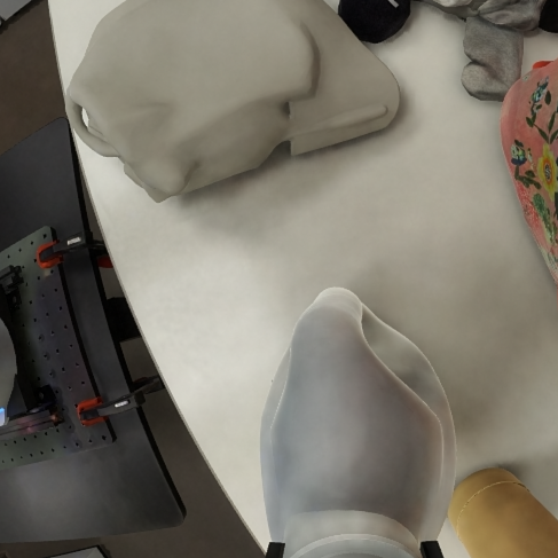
Are the camera and the spot at pixel (293, 540) separated by more than 69 mm? Write 1 for yes and 0 for no. 1
How much more distant from the viewpoint is the yellow bottle at (486, 513) than the white detergent jug at (347, 402)? By about 140 mm.
Could you tell me how far apart the yellow bottle at (486, 513) and the crumpled grey cloth at (525, 2) really are? Best guess: 556 mm.
Compute the depth of the spot at pixel (448, 327) in camera coordinates. Roughly 373 mm from the viewpoint.
please estimate depth for the crumpled grey cloth at (525, 2) Somewhere near 320 mm.
What distance separates the spot at pixel (343, 232) from the camera? Estimated at 389 mm.
